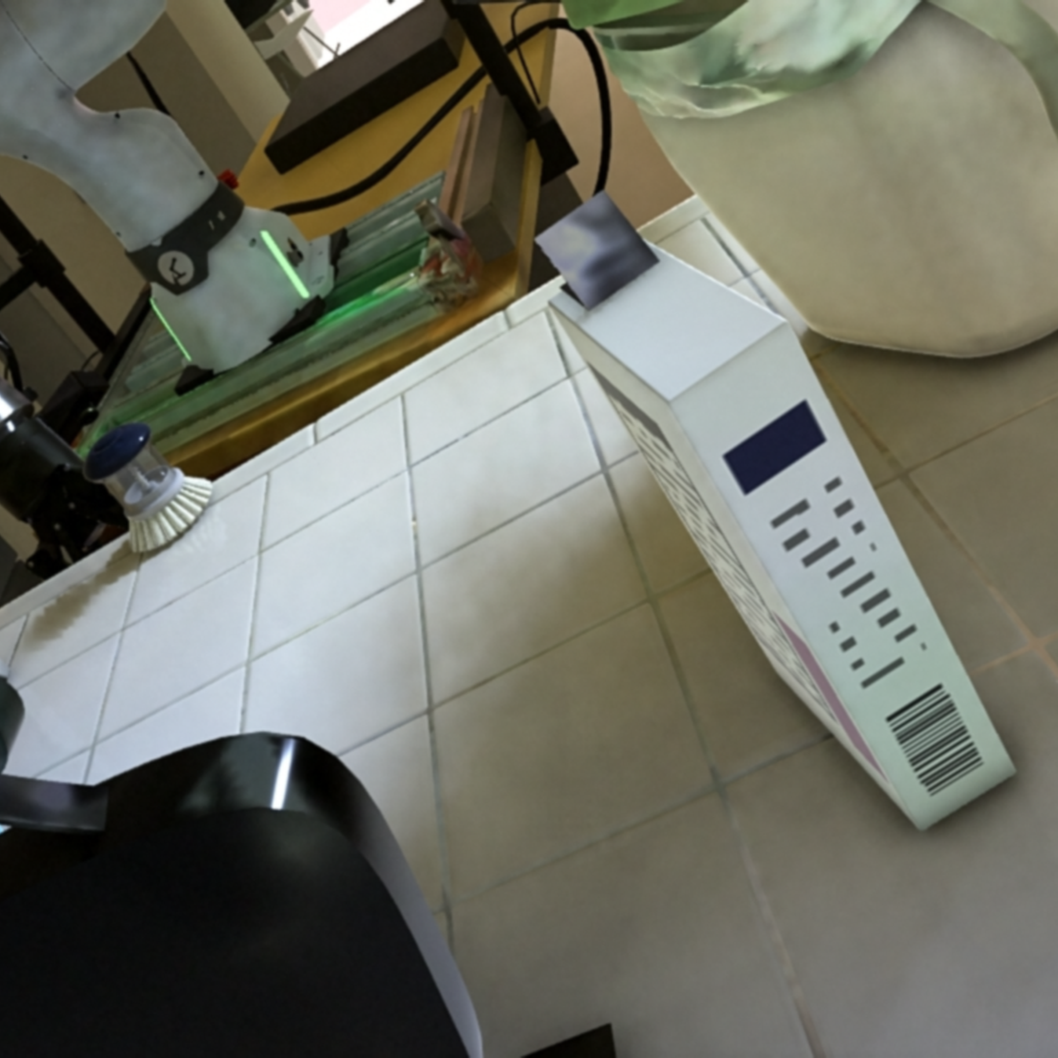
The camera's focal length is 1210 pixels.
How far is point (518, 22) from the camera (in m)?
1.703
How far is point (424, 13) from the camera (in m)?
1.877
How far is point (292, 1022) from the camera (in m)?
0.292
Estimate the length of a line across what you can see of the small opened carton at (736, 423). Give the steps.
True size ≈ 21.1 cm
Opposite edges: (595, 194), (969, 801)
Size in the image = √((969 − 595)² + (801 − 194)²) = 713 px
